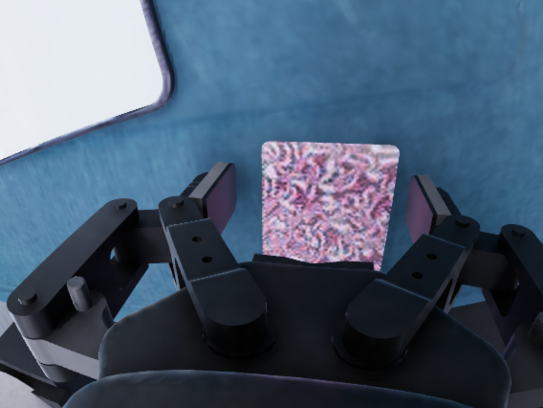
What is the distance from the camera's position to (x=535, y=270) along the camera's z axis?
0.08 metres

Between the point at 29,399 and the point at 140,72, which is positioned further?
the point at 29,399

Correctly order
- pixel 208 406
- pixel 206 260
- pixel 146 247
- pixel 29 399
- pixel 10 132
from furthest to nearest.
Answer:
1. pixel 29 399
2. pixel 10 132
3. pixel 146 247
4. pixel 206 260
5. pixel 208 406

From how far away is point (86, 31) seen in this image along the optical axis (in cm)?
14.1

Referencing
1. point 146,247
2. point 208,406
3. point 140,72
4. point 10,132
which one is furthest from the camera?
point 10,132

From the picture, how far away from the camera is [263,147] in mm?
156

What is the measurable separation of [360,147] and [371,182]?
0.02m

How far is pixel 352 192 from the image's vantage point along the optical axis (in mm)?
160

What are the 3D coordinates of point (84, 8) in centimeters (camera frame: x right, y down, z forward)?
(-9.0, -8.5, 13.6)

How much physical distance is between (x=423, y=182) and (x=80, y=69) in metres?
0.16

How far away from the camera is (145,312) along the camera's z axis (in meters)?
0.07

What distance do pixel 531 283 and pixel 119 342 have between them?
96 mm

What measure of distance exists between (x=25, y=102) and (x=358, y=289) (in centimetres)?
19.2

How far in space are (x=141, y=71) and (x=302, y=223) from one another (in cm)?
10.1

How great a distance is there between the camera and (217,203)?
13.5cm

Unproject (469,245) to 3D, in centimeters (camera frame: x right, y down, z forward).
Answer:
(5.5, 1.3, 9.1)

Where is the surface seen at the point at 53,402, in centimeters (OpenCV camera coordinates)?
(-24.8, 23.1, 32.2)

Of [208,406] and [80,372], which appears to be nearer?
[208,406]

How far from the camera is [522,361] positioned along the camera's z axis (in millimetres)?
62

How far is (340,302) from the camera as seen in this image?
0.08m

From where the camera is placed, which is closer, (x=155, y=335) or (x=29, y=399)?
(x=155, y=335)

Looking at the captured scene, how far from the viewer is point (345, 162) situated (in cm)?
15.4

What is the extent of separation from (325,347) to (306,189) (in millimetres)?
103
